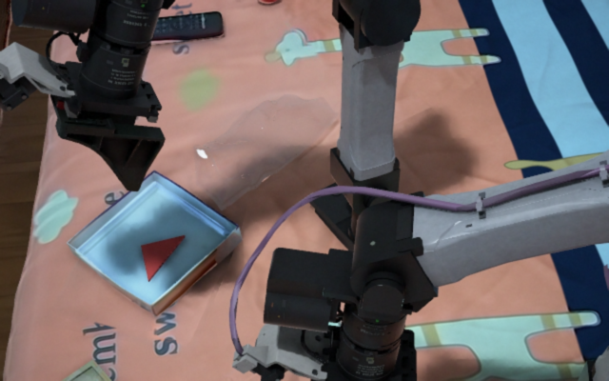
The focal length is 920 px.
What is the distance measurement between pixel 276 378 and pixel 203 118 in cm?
63.6

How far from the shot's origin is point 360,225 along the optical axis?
0.777 meters

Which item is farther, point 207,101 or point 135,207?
point 207,101

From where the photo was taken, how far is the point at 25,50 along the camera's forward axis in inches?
33.60

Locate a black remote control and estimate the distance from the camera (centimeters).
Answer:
[200,25], 156.2 centimeters

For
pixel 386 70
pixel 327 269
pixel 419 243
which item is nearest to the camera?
pixel 419 243

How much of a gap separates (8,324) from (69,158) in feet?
1.625

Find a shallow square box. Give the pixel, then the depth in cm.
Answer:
(206, 243), 123.9 cm

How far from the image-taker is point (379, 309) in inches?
29.53

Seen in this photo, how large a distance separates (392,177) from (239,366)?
345mm

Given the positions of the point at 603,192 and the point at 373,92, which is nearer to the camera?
the point at 603,192

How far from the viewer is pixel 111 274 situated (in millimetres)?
1207

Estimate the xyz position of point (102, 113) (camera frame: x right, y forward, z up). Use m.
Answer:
(-0.191, 0.868, 0.072)

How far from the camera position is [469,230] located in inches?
27.97

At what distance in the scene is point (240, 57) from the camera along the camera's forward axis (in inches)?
59.88

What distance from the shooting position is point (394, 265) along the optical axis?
731mm

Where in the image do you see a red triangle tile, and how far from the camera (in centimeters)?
(156, 258), 121.6 centimeters

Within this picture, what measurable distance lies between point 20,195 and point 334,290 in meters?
1.323

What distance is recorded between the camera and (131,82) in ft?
2.812

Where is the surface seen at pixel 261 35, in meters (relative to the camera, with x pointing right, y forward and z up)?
(-0.074, 1.564, 0.264)
